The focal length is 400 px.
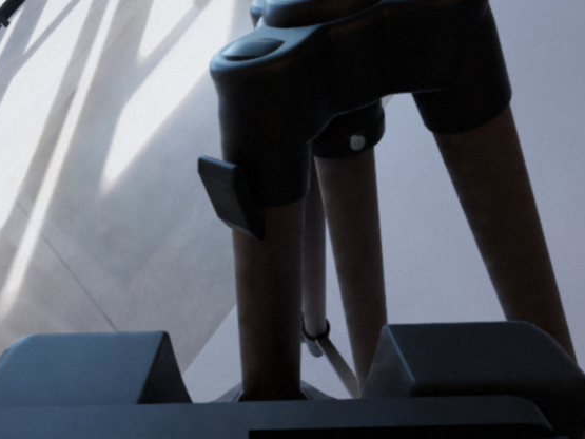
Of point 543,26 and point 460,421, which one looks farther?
point 543,26

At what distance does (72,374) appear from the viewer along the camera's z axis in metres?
0.042

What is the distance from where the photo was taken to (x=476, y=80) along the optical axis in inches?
3.69

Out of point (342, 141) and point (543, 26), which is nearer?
point (342, 141)

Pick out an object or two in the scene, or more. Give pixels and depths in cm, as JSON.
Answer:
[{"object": "tripod", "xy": [343, 60], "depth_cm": 8.8}]

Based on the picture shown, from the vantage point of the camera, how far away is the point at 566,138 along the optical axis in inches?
19.54

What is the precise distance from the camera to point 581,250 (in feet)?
1.440

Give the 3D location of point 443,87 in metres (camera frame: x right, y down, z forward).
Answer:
(0.034, -0.030, 0.094)

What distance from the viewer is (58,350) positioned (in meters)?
0.045

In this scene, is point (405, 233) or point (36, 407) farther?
point (405, 233)

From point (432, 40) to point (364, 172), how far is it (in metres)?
0.040

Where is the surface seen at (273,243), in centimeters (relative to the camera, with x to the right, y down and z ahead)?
(-0.5, 0.6, 9.6)

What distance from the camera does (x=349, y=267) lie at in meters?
0.143

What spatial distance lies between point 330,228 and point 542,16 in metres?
0.621

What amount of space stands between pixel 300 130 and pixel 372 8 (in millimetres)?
29

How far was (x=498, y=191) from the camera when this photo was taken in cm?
11.3

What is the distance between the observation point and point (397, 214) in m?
0.530

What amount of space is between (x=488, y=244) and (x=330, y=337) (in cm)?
38.7
